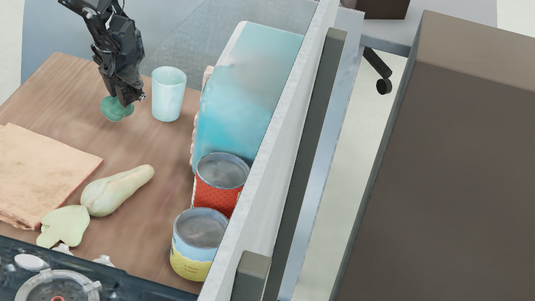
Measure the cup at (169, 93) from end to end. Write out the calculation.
Actual size ≈ 8.1 cm
Edge pixels: (169, 66), (169, 121)
Apparent size = 121 - 66 = 55 px
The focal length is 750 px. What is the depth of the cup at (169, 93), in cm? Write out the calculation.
Depth = focal length * actual size / apparent size = 750 * 8.1 / 55 = 110.5 cm
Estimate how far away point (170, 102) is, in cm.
107.0
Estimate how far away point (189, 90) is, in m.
1.167
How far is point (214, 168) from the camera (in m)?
0.911
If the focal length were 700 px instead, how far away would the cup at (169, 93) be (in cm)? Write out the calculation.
Depth = focal length * actual size / apparent size = 700 * 8.1 / 55 = 103.1 cm
